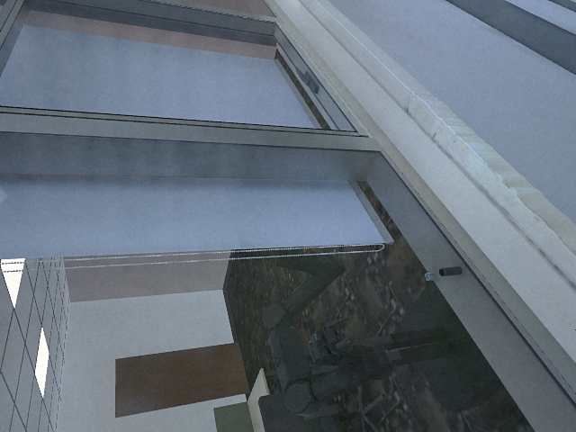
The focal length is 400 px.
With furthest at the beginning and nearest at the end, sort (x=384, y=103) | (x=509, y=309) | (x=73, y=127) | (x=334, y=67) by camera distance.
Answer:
(x=334, y=67)
(x=384, y=103)
(x=73, y=127)
(x=509, y=309)

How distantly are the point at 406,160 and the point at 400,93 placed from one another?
0.271 metres

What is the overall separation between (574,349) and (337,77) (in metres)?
1.427

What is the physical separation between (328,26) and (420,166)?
104.7 cm

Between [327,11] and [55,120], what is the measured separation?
1.488 meters

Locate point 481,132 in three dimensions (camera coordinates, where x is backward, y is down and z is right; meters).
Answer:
(-1.768, -0.365, 0.846)

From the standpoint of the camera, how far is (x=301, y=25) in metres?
2.283

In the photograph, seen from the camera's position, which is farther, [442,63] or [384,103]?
[442,63]

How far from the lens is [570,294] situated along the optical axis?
938 millimetres

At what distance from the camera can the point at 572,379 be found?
2.876ft

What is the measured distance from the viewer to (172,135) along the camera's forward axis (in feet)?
3.931

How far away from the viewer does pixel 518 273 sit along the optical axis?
1.048 metres

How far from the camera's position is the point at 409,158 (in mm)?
1433

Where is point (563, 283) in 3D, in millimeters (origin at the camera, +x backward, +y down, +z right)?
(-953, 161, 652)

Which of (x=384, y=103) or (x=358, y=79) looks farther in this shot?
(x=358, y=79)

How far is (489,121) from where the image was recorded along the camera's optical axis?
74.61 inches

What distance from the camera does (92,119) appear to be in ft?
3.833

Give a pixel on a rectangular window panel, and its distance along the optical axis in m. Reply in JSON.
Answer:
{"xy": [87, 60], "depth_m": 1.405}
